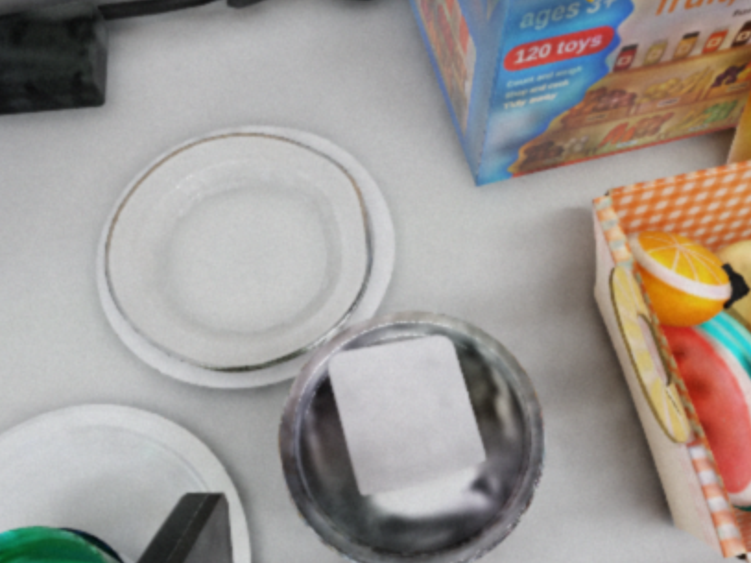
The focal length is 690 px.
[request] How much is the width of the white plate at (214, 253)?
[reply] 16 centimeters.
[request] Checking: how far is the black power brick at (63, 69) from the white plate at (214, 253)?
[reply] 16 centimeters.
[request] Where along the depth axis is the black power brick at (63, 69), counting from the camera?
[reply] 44 centimeters.
